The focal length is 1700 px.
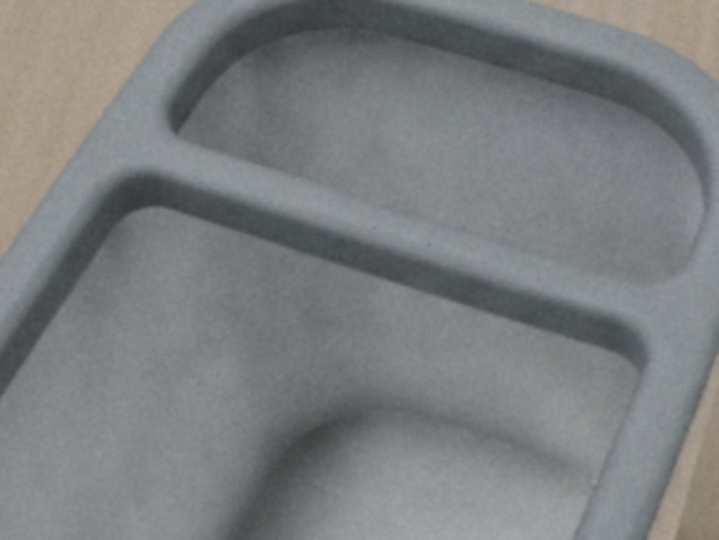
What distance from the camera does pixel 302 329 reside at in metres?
0.274

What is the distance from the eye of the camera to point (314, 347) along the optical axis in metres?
0.279

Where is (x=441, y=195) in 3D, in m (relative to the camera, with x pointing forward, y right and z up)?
(0.245, 0.012, 0.011)

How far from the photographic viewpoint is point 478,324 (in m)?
0.267

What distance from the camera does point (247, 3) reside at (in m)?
0.214

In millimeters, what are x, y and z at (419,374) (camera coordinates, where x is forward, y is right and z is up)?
(286, 10, -18)

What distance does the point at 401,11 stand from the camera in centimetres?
21.5

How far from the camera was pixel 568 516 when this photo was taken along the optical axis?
283 mm

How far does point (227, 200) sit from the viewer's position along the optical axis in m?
0.198

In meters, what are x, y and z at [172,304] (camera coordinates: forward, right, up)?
(0.235, -0.025, -0.005)

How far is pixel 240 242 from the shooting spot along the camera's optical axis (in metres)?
0.248

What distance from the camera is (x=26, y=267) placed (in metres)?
0.192
